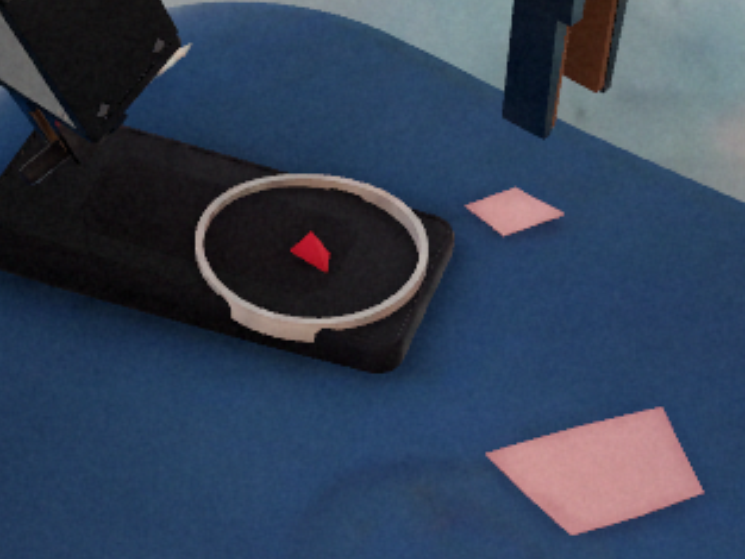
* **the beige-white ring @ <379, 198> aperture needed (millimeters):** 83
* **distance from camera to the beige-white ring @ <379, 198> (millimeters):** 980
